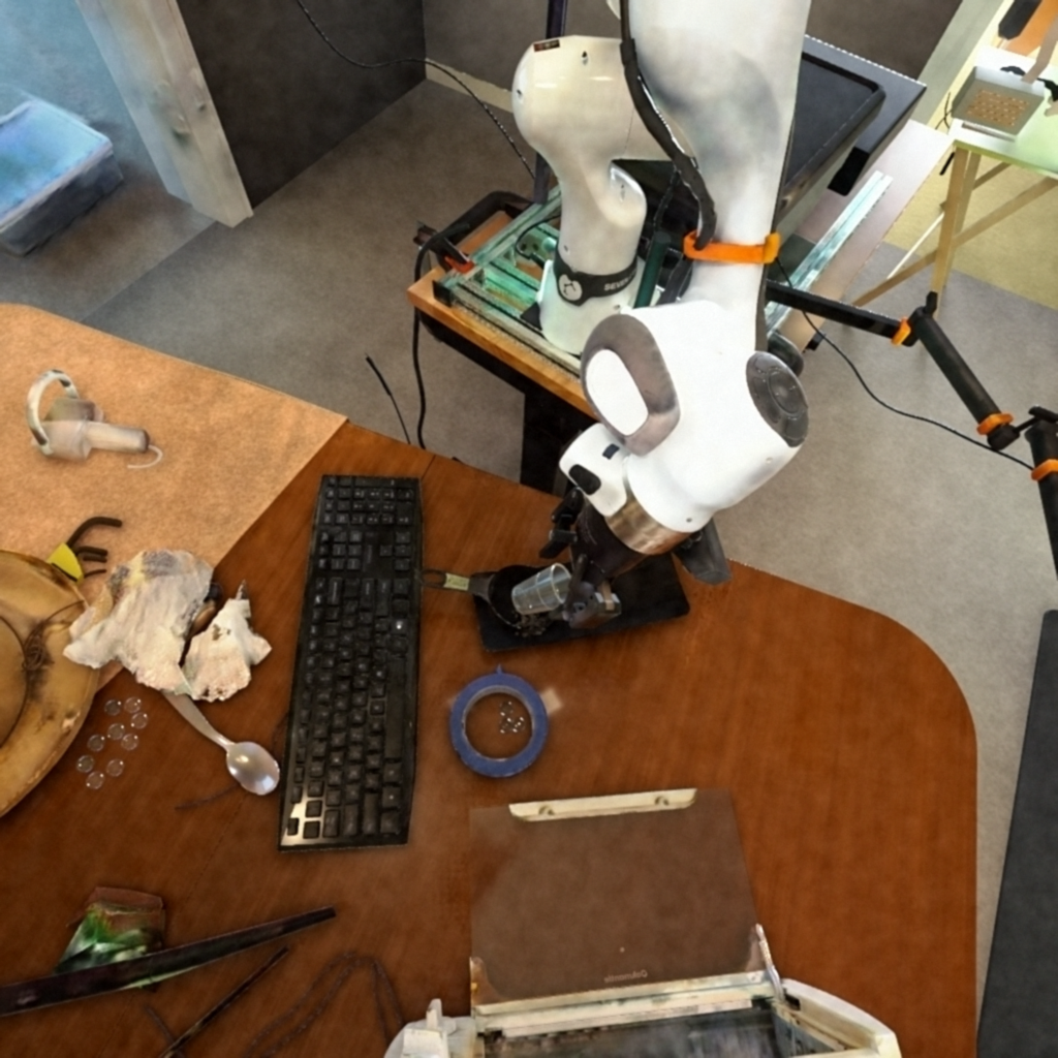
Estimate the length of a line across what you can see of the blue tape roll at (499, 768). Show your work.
Physical span ~ 10.8 cm
Edges: (462, 760), (534, 689)
Span in pixels = sqrt((534 - 462)**2 + (760 - 689)**2) = 101 px
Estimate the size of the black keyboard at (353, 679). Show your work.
Physical span ~ 43.7 cm
Edges: (344, 848), (364, 475)
Span in pixels = sqrt((364 - 344)**2 + (848 - 475)**2) = 374 px
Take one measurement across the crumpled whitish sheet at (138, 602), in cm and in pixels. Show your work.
Physical span ~ 13.4 cm
Edges: (128, 669), (147, 552)
Span in pixels = sqrt((147 - 128)**2 + (669 - 552)**2) = 119 px
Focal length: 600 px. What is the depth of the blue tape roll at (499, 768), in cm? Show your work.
Distance = focal length * physical span / span in pixels = 600 * 10.8 / 101 = 64.2 cm
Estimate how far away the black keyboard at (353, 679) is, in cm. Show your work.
Distance = focal length * physical span / span in pixels = 600 * 43.7 / 374 = 70.1 cm
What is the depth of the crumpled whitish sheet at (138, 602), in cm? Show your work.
Distance = focal length * physical span / span in pixels = 600 * 13.4 / 119 = 67.6 cm
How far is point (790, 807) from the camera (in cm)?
66.1
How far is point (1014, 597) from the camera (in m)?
1.675
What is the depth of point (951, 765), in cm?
69.4
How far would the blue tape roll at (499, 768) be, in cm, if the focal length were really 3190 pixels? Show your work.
Distance = focal length * physical span / span in pixels = 3190 * 10.8 / 101 = 341.1 cm
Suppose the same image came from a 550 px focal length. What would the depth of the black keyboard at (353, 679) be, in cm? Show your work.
Distance = focal length * physical span / span in pixels = 550 * 43.7 / 374 = 64.3 cm
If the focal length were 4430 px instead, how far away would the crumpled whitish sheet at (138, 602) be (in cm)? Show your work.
Distance = focal length * physical span / span in pixels = 4430 * 13.4 / 119 = 498.8 cm
